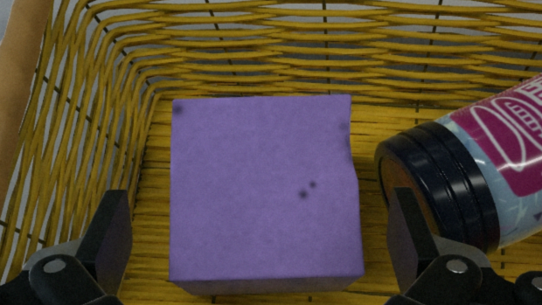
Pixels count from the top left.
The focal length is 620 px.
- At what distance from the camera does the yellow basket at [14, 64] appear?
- 7.6 inches
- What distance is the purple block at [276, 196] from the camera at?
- 7.4 inches
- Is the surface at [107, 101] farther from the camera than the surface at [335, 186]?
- yes
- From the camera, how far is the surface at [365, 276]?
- 9.4 inches
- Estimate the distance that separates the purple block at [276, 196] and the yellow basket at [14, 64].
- 3.6 inches
